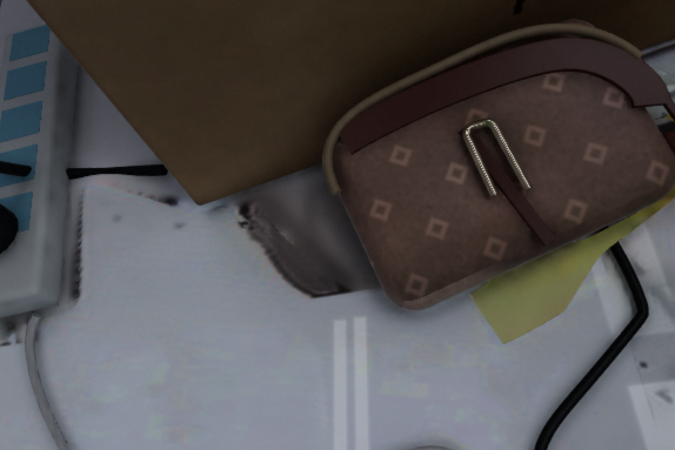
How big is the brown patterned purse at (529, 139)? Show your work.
Physical size ~ 18.9 cm
Opposite edges: (351, 223), (661, 79)
Size in the image = sqrt((661 - 351)**2 + (223 - 79)**2) = 342 px
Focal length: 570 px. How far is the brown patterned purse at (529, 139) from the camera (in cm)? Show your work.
Distance from the camera = focal length * physical size / size in the image = 570 * 18.9 / 342 = 31.5 cm
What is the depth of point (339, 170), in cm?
34.0
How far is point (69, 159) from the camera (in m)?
0.451
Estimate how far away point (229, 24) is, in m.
0.285
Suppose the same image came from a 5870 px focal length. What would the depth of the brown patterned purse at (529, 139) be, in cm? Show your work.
Distance from the camera = focal length * physical size / size in the image = 5870 * 18.9 / 342 = 324.4 cm
